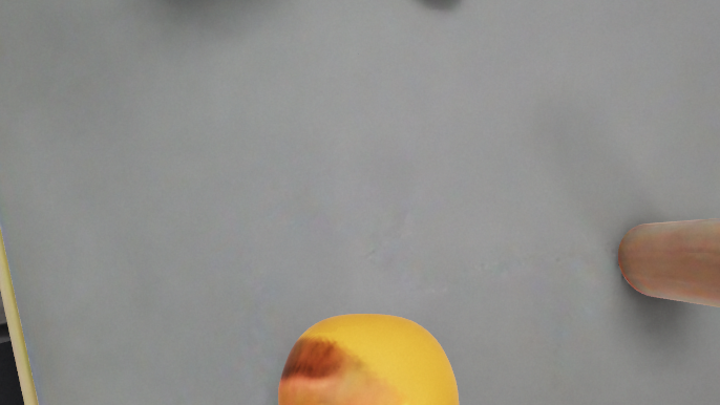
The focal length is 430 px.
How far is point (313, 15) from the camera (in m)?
0.285
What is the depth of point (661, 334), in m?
0.256
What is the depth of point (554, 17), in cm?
29.2
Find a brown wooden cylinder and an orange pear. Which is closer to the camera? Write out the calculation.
Brown wooden cylinder: at (716, 249), depth ≈ 19.6 cm
Orange pear: at (390, 386), depth ≈ 14.3 cm
Compare the depths: 14.3 < 19.6
Closer to the camera: orange pear
